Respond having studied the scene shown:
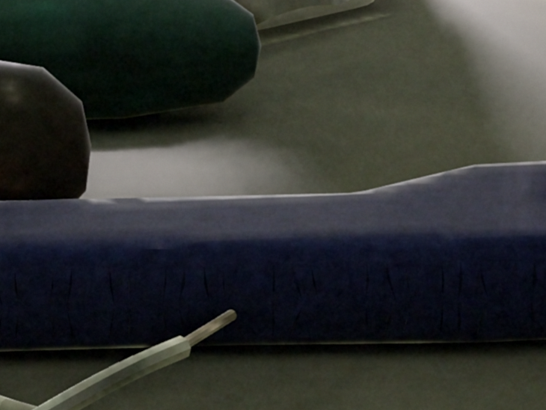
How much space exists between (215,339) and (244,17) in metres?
0.116

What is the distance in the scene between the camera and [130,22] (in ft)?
1.884

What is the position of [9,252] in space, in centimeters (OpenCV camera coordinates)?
(-3.9, 0.7, 47.3)

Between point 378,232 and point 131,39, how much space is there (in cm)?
10.7

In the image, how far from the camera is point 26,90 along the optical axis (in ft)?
1.670

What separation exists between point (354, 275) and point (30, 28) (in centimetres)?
12.0

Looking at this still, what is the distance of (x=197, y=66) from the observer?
577mm

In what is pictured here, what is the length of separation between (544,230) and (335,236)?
0.032 m

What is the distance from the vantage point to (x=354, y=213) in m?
0.489

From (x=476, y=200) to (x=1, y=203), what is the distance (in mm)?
73

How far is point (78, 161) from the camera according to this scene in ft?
1.679

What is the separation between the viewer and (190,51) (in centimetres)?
57.6

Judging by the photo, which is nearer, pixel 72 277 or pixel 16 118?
pixel 72 277

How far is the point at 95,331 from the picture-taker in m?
0.476

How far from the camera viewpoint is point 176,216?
487 mm

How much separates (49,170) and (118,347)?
0.134ft

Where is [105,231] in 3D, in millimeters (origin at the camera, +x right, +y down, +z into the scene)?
(-25, 4, 480)

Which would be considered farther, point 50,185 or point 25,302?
point 50,185

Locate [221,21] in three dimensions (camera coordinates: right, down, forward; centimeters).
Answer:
(-0.9, -3.3, 57.7)

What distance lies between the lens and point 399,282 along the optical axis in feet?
1.564
